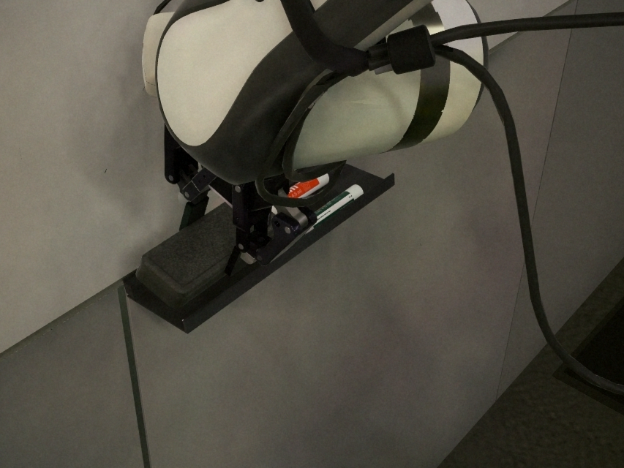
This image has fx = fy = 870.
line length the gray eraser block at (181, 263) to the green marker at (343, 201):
9.2 inches
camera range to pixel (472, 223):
53.8 inches
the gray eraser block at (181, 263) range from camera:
27.2 inches
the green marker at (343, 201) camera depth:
34.3 inches
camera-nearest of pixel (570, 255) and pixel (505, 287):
pixel (505, 287)
